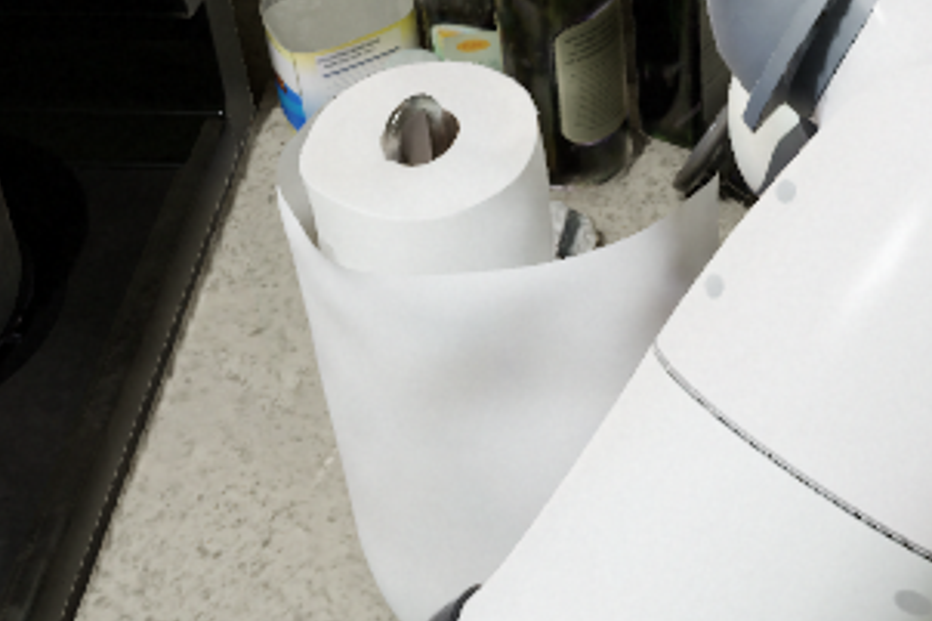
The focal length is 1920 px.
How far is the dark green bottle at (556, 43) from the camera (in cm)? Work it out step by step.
Real size ≈ 8.4 cm
Edges: (500, 49), (623, 37)
Size in pixels = √((623 − 500)² + (49 − 37)²) = 124 px
Depth = focal length × real size ÷ size in pixels = 1920 × 8.4 ÷ 124 = 130.1 cm
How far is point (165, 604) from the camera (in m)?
1.10
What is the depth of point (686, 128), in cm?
137.0
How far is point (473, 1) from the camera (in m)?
1.32
